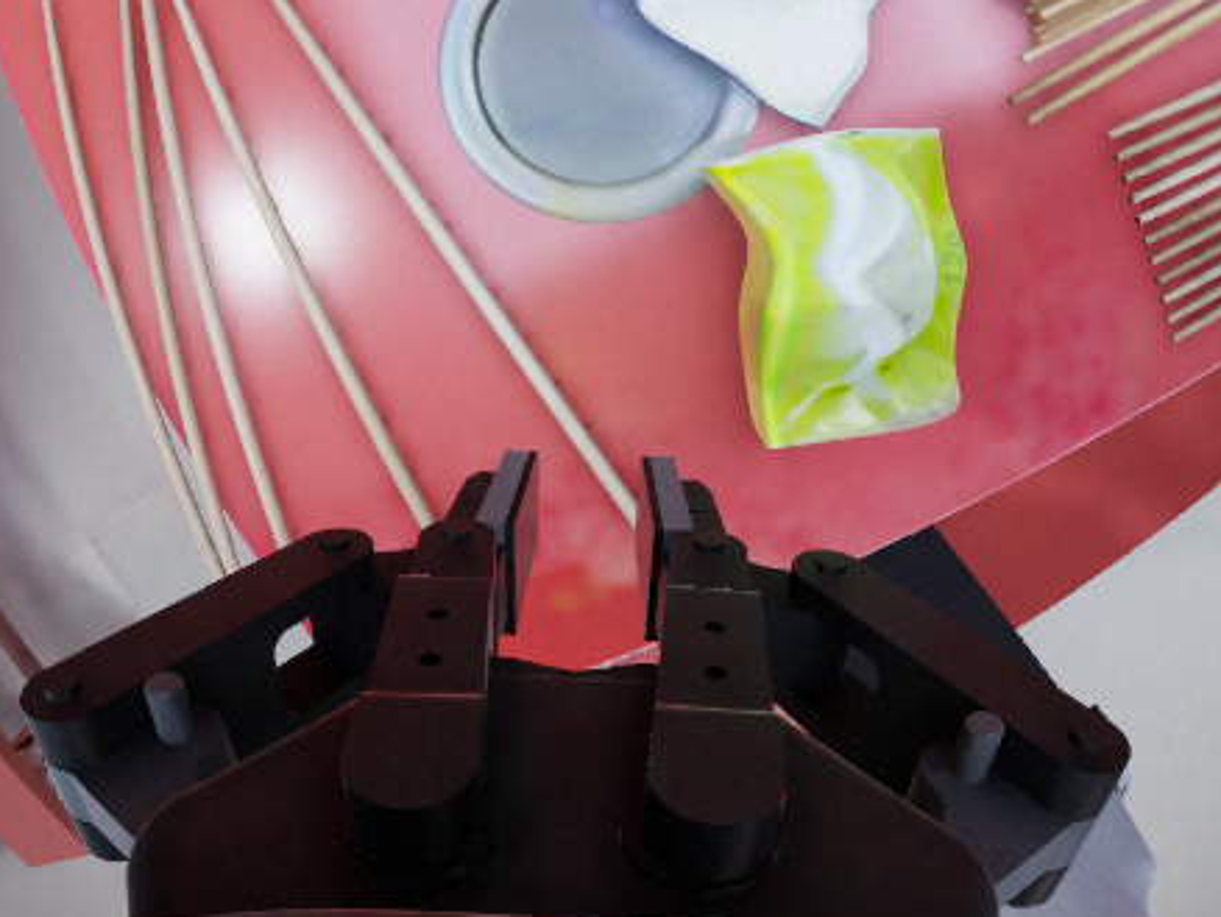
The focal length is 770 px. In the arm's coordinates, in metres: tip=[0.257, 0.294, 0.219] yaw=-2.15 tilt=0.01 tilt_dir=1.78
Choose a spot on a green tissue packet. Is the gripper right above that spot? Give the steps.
Green tissue packet: pixel (887, 327)
Spot straight below the gripper: (601, 340)
Error right in the picture ≈ 0.091 m
Error up in the picture ≈ 0.025 m
Picture right, in the arm's axes = (cos(yaw), sin(yaw)) = (cos(-2.15), sin(-2.15)) = (-0.547, -0.837)
Picture up, in the arm's axes = (-sin(yaw), cos(yaw)) = (0.837, -0.547)
Move = error right * picture right + error up * picture up = 0.091 * (-0.547, -0.837) + 0.025 * (0.837, -0.547) = (-0.029, -0.090) m
Goal = tip + move = (0.257, 0.294) + (-0.029, -0.090) = (0.228, 0.204) m
Length of the move = sqrt((-0.029)^2 + (-0.090)^2) = 0.095 m
Lined up (within 0.02 m)? 0.095 >= 0.02, so no
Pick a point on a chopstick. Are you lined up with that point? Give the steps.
Chopstick: pixel (600, 458)
Spot straight below the gripper: (601, 340)
Error right in the picture ≈ 0.002 m
Error up in the picture ≈ -0.048 m
Picture right, in the arm's axes = (cos(yaw), sin(yaw)) = (cos(-2.15), sin(-2.15)) = (-0.547, -0.837)
Picture up, in the arm's axes = (-sin(yaw), cos(yaw)) = (0.837, -0.547)
Move = error right * picture right + error up * picture up = 0.002 * (-0.547, -0.837) + (-0.048) * (0.837, -0.547) = (-0.041, 0.025) m
Goal = tip + move = (0.257, 0.294) + (-0.041, 0.025) = (0.216, 0.319) m
Length of the move = sqrt((-0.041)^2 + 0.025^2) = 0.048 m
Lined up (within 0.02 m)? 0.048 >= 0.02, so no
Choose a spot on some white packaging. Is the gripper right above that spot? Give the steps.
White packaging: pixel (768, 43)
Spot straight below the gripper: (601, 340)
Error right in the picture ≈ 0.056 m
Error up in the picture ≈ 0.119 m
Picture right, in the arm's axes = (cos(yaw), sin(yaw)) = (cos(-2.15), sin(-2.15)) = (-0.547, -0.837)
Picture up, in the arm's axes = (-sin(yaw), cos(yaw)) = (0.837, -0.547)
Move = error right * picture right + error up * picture up = 0.056 * (-0.547, -0.837) + 0.119 * (0.837, -0.547) = (0.069, -0.112) m
Goal = tip + move = (0.257, 0.294) + (0.069, -0.112) = (0.326, 0.182) m
Length of the move = sqrt(0.069^2 + (-0.112)^2) = 0.132 m
Lined up (within 0.02 m)? 0.132 >= 0.02, so no
